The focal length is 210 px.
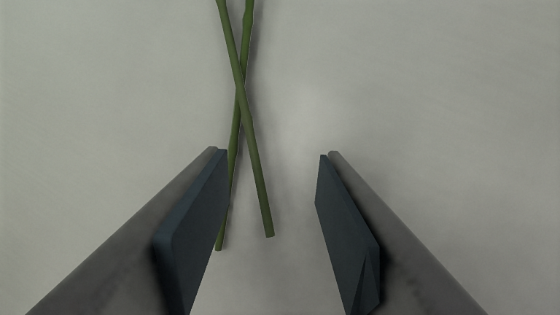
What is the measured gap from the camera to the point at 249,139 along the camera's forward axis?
11.3 centimetres

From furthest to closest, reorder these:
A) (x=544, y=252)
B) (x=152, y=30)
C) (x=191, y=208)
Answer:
(x=152, y=30), (x=544, y=252), (x=191, y=208)

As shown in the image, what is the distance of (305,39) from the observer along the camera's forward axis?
12.9 centimetres

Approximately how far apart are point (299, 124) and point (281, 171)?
30 millimetres

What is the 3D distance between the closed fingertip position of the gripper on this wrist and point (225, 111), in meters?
0.075

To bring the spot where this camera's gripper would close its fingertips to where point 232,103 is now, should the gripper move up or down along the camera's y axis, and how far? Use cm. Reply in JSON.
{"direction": "up", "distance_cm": 4.1}

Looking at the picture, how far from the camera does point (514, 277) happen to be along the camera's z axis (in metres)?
0.108

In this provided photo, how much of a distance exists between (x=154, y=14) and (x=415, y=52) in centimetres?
16.8

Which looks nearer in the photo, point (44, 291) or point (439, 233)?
point (439, 233)

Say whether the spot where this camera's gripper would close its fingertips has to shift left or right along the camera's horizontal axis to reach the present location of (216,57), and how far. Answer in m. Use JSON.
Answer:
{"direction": "left", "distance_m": 0.038}

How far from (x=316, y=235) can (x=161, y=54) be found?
0.505 feet

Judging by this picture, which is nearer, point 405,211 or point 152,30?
point 405,211

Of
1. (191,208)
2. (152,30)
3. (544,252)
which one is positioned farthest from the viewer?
(152,30)

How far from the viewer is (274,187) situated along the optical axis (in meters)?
0.129

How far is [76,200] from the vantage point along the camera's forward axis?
0.152m

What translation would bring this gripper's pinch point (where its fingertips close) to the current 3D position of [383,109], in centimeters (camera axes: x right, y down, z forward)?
(6.1, -3.4, 4.2)

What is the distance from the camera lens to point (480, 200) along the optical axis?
11.1 cm

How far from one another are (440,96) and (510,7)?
0.056 m

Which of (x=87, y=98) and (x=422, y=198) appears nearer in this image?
(x=422, y=198)

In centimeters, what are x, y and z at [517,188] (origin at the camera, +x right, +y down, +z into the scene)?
(12.0, 1.6, 10.9)

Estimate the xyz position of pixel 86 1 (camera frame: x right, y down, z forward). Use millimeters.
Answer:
(-140, -113, 155)

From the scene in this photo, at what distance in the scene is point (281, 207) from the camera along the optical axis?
128mm

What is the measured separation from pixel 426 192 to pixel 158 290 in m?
0.127

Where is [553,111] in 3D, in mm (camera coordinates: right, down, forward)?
(137, -23, 107)

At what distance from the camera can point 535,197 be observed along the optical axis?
0.353ft

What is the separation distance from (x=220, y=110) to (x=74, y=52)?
0.123 meters

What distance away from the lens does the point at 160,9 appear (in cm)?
14.5
